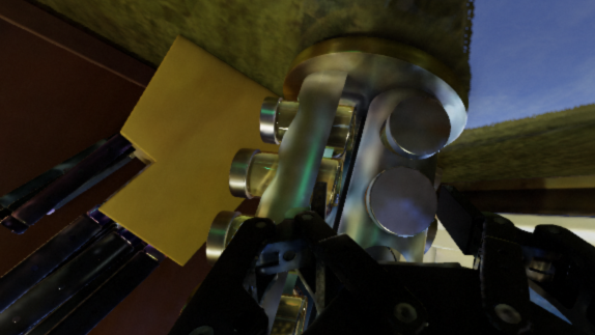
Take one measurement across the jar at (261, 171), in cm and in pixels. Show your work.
Physical span ≈ 4.0 cm
Edges: (253, 197), (268, 151)
Apparent span = √((268 − 253)² + (197 − 151)²) = 48 px
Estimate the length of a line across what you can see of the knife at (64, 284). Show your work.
Physical span ≈ 2.3 cm
Edges: (54, 271), (72, 295)
Apparent span = √((72 − 54)² + (295 − 271)²) = 30 px
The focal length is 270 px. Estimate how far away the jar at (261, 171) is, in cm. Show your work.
Depth = focal length × physical span / apparent span = 270 × 4.0 / 48 = 22.5 cm
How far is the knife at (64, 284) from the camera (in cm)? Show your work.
Depth = focal length × physical span / apparent span = 270 × 2.3 / 30 = 20.7 cm
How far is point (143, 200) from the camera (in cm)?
24.3
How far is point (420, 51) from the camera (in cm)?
20.9
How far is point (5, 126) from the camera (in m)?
0.276
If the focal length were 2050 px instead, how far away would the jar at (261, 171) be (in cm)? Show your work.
Depth = focal length × physical span / apparent span = 2050 × 4.0 / 48 = 170.8 cm
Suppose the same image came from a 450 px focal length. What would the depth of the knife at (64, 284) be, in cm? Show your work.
Depth = focal length × physical span / apparent span = 450 × 2.3 / 30 = 34.5 cm
